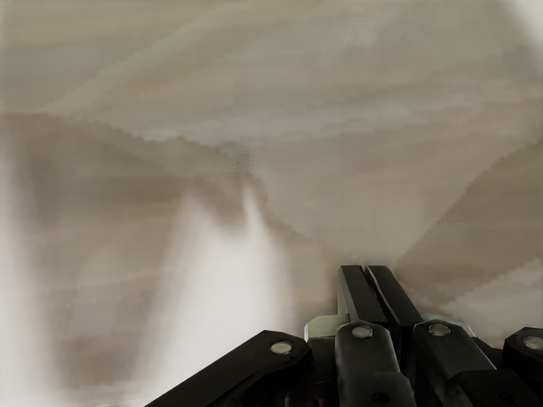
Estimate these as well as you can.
Q1. Work out how much the end effector should move sideways and vertically to point at the spot at <286, 217>.
[1] right: 0.021 metres, up: 0.013 metres [2] left: 0.021 metres, up: 0.013 metres
A1. [2]

Q2. Is the spot at <457, 87> left or right of the robot hand?
[1] right [2] left
A2. [1]

Q3. Measure the gap from the fingertips to the spot at <329, 80>.
[1] 0.017 metres [2] 0.115 metres [3] 0.061 metres [4] 0.032 metres
A3. [2]

